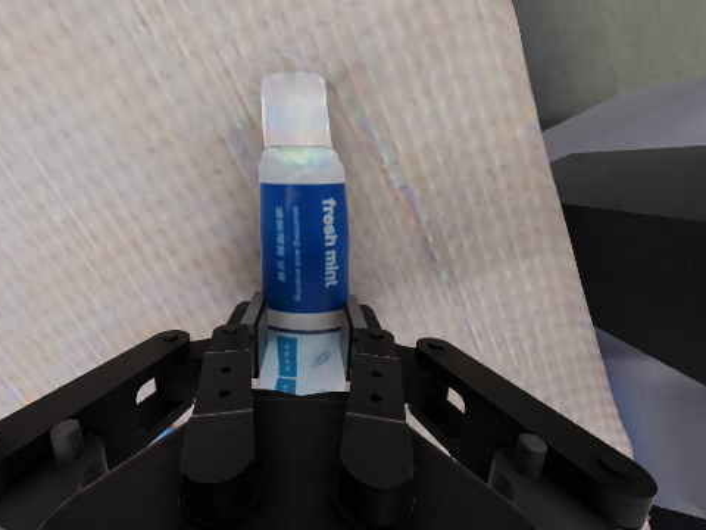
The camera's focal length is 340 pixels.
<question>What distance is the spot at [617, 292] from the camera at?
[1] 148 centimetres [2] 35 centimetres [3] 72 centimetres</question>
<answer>[2]</answer>
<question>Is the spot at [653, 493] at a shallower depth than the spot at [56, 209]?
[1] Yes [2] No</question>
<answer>[1]</answer>
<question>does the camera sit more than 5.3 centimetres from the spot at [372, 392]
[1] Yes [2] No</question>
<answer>[1]</answer>
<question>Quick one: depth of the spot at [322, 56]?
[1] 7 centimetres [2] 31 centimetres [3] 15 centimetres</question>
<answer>[3]</answer>
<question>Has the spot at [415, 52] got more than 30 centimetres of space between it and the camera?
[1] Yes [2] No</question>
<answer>[2]</answer>
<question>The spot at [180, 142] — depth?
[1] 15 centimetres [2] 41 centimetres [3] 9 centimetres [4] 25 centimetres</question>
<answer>[1]</answer>
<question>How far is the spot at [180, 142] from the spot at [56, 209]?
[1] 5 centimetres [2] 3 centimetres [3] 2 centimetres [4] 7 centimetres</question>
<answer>[4]</answer>
